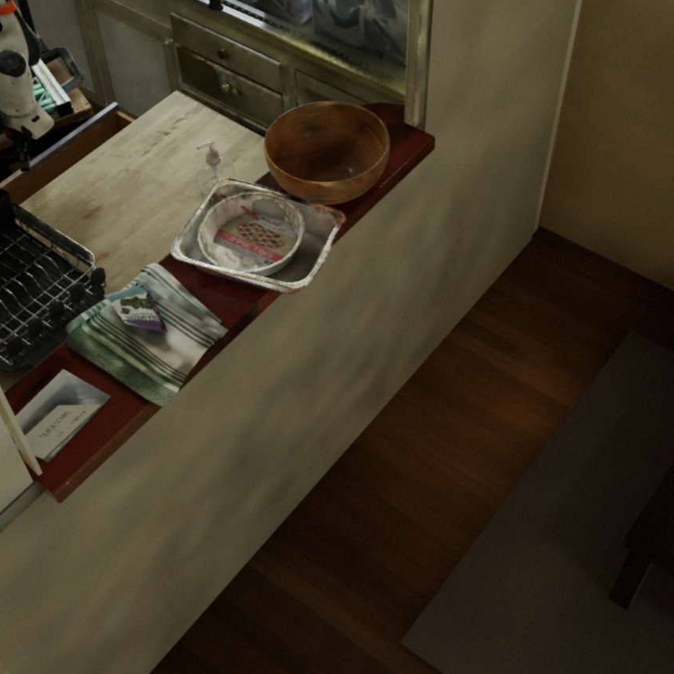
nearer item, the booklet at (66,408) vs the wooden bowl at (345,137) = The booklet.
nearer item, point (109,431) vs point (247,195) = Point (109,431).
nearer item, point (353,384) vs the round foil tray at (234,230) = The round foil tray at (234,230).
